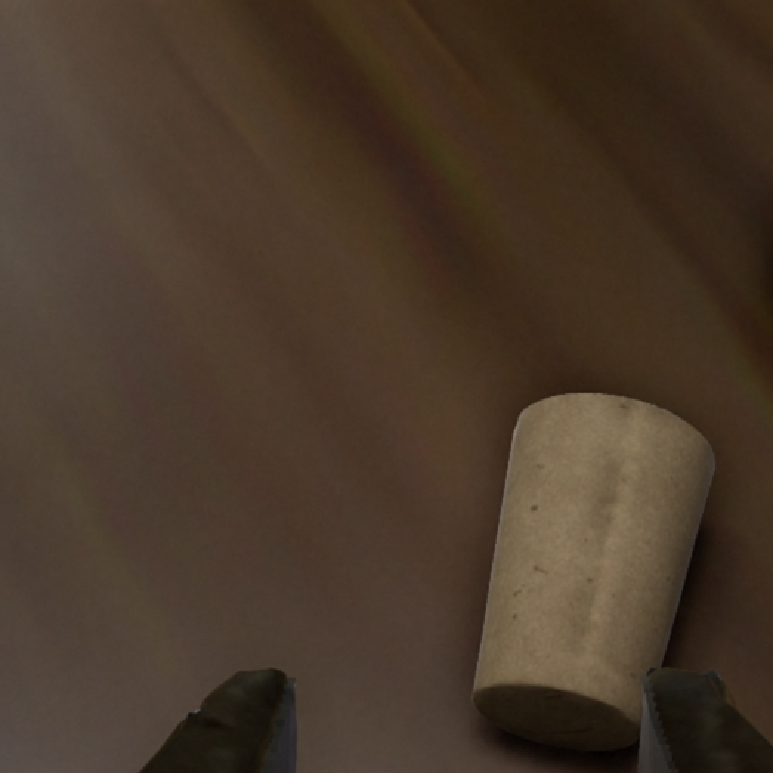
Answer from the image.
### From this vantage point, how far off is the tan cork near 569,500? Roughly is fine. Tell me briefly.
Looks like 15 cm.

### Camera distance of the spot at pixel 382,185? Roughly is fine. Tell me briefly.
Estimated at 20 cm.

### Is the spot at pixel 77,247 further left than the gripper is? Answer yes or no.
yes

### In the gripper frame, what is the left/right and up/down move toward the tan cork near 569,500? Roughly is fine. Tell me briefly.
Move 1 cm right and 1 cm down.

